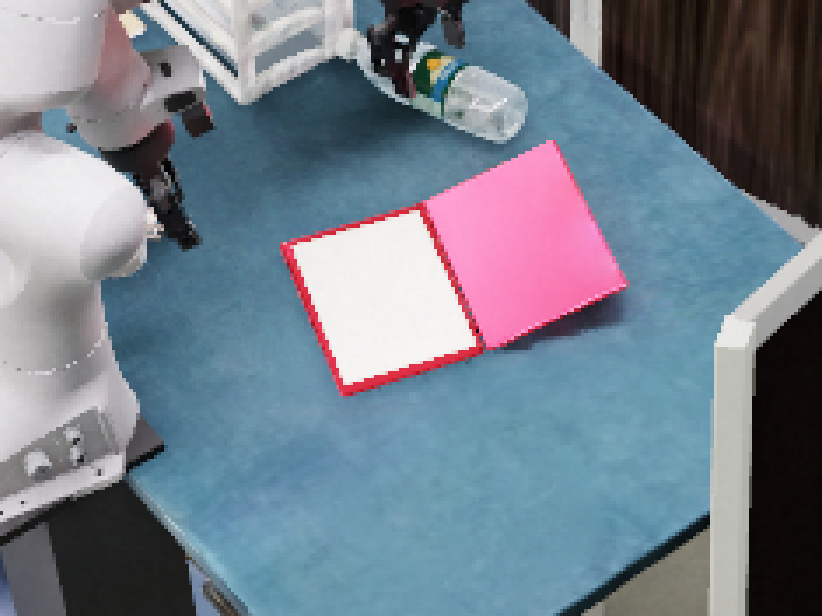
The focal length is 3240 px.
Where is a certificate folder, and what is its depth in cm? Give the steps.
Location: (404, 302)
Edge pixels: (311, 325), (594, 218)
Apparent size = sqrt((594 - 311)^2 + (325 - 218)^2) = 303 px
True size ≈ 30.7 cm
Depth = focal length * true size / apparent size = 3240 * 30.7 / 303 = 328.3 cm
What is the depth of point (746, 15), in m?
3.840
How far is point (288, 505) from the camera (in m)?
3.114
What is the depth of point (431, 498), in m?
3.119
